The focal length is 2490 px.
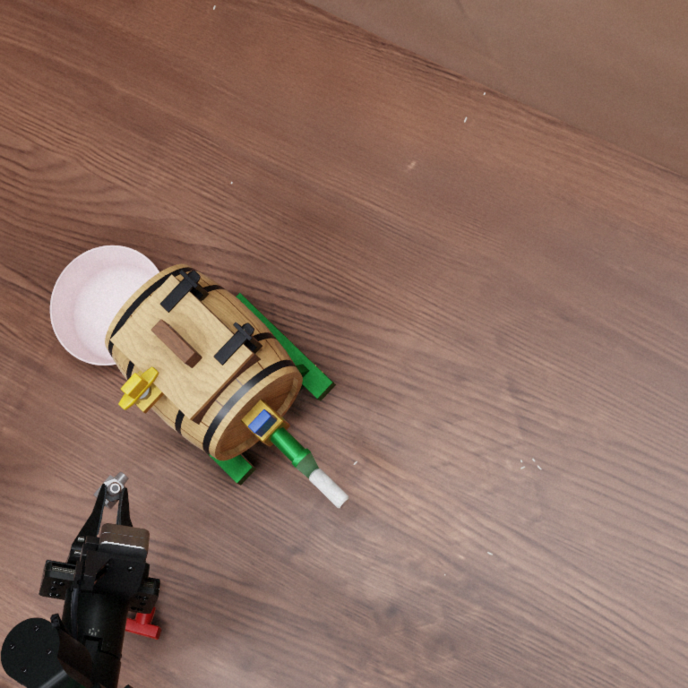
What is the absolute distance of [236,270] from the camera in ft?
8.04

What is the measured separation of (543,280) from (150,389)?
0.40 m

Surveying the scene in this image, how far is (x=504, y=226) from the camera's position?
2.40 m

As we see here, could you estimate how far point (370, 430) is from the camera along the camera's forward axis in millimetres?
2387

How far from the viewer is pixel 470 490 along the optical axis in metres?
2.35

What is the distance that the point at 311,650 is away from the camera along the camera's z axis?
7.736 ft

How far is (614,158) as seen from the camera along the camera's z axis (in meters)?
2.38

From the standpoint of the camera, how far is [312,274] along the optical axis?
2431mm

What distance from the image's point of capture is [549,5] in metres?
2.01

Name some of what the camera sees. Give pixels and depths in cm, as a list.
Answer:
- yellow knob [137,392]: 223.1 cm
- crank [339,497]: 230.3 cm
- hatch lid [187,327]: 224.6 cm

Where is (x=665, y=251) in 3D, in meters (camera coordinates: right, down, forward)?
(0.304, -0.088, 2.356)

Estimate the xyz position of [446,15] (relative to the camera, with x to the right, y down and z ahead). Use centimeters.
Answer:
(9.2, -29.3, 222.5)

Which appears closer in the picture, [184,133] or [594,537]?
[594,537]

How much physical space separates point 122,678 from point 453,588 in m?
0.33

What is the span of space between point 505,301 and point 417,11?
0.30 m

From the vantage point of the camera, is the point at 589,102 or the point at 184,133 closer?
the point at 589,102

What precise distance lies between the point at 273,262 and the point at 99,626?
0.45 meters

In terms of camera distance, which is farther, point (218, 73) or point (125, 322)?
point (218, 73)
